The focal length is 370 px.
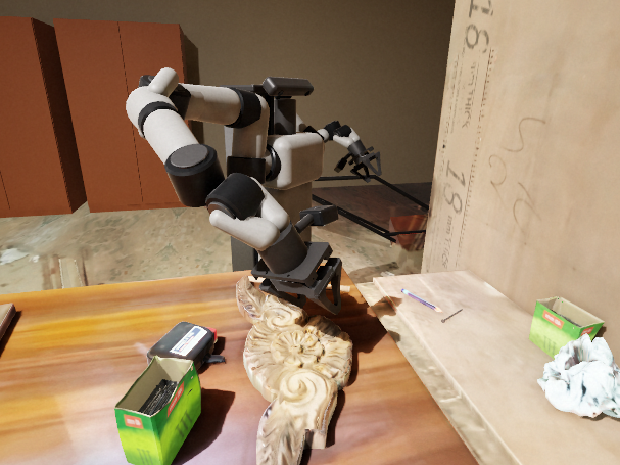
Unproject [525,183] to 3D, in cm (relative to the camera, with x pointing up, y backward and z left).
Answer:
(9.1, -68.3, -39.5)

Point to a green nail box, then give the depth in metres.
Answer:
(156, 436), 0.359 metres

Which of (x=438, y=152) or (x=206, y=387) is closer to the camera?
(x=206, y=387)

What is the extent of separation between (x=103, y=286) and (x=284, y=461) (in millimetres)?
492

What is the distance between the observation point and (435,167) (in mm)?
970

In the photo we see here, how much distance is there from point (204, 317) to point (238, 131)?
446mm

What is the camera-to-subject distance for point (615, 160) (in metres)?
0.524

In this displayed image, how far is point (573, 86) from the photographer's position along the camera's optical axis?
575mm

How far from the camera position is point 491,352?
595 mm

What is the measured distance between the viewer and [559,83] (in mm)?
598

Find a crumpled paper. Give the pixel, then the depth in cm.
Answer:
(573, 380), 49.2 cm

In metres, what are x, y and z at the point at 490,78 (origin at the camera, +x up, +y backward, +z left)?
(0.315, -0.747, -0.367)

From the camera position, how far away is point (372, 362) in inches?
20.98

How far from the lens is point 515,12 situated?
0.672 m

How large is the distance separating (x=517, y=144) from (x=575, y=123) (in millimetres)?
120

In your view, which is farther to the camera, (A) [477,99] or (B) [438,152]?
(B) [438,152]

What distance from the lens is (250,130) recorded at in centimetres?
84.0

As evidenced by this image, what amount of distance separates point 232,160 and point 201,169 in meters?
0.445

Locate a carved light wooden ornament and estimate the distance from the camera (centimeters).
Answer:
(294, 367), 49.3 centimeters

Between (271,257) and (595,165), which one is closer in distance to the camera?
(271,257)
